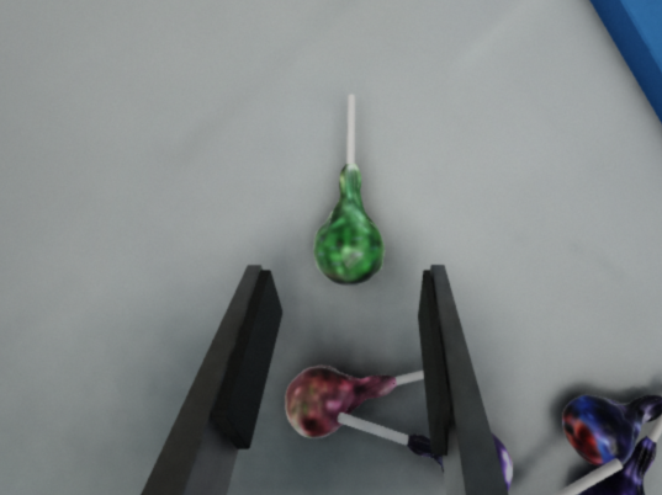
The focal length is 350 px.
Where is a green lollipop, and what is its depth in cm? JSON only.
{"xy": [348, 233], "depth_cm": 13.3}
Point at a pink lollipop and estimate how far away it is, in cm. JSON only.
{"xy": [306, 415], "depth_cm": 13.6}
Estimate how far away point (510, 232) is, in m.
0.159
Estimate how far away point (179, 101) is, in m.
0.154
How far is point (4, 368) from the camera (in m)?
0.162
